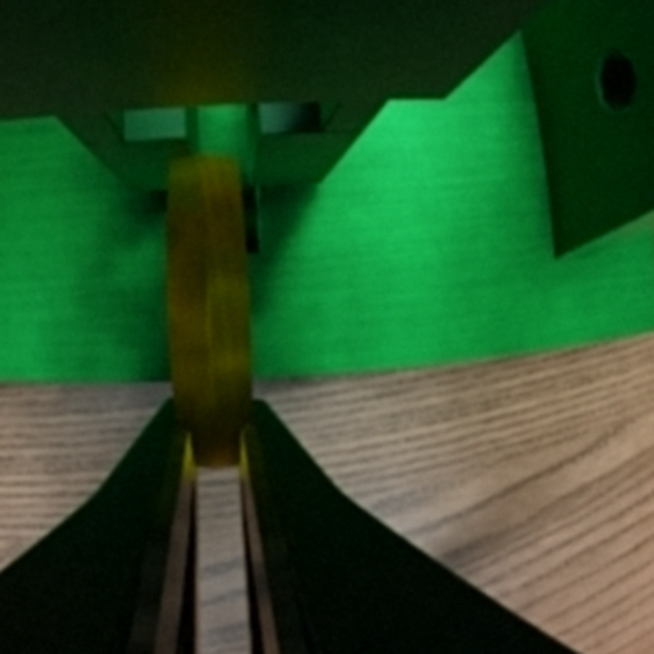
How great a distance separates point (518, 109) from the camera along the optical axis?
0.134m

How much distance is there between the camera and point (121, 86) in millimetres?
41

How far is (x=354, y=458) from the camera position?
0.500ft

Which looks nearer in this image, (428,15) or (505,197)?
(428,15)

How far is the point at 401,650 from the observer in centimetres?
3.5

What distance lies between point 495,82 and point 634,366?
0.098 meters

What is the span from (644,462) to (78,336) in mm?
174

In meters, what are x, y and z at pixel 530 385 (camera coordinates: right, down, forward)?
(0.059, 0.018, 0.160)

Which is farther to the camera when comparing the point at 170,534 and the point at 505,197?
the point at 505,197

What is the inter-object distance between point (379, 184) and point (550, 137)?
1.82 inches

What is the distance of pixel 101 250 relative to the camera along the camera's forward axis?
11.9 centimetres

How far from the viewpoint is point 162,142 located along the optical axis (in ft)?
0.265

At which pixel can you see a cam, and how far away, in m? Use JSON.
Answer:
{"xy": [209, 303], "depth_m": 0.068}

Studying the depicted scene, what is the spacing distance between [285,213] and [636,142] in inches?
3.04

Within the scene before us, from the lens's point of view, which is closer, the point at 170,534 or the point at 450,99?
the point at 170,534

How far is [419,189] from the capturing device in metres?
0.131

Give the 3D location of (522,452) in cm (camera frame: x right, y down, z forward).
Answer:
(5.8, 3.8, 16.1)

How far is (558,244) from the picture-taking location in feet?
0.442
